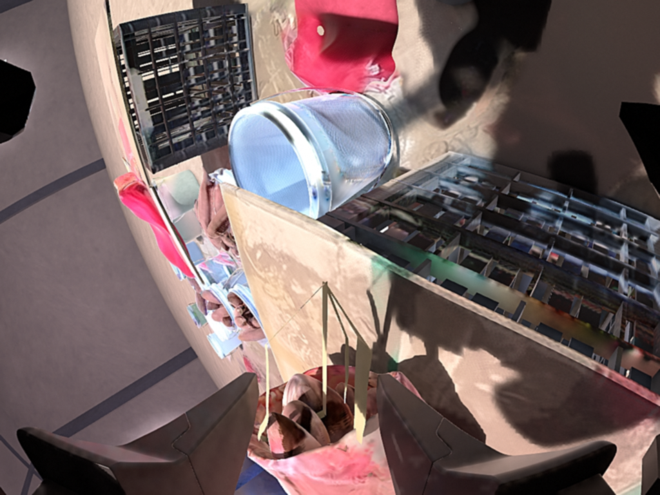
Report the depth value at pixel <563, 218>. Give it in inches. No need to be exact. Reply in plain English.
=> Somewhere near 10 in.
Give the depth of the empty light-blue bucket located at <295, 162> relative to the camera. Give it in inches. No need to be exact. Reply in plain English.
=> 23 in from the camera.
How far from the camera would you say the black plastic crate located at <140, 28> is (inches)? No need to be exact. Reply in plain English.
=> It's roughly 17 in from the lens.
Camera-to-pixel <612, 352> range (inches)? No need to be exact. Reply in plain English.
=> 5 in from the camera.
